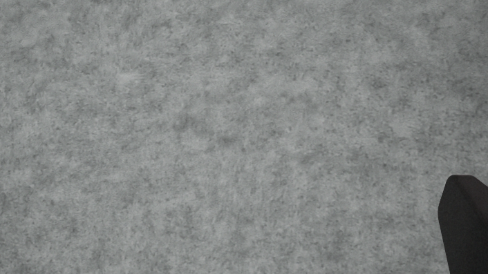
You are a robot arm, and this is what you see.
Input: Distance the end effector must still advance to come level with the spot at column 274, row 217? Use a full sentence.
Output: Along the tool axis, the spot at column 274, row 217 sits beyond the tool tip by 19 cm.
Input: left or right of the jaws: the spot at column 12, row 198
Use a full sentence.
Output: Compared with the jaws, the spot at column 12, row 198 is off to the left.
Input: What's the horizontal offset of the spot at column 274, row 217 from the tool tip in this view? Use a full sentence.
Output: With respect to the gripper tips, the lateral displacement of the spot at column 274, row 217 is 4 cm right.
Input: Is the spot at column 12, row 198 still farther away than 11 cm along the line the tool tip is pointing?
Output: yes
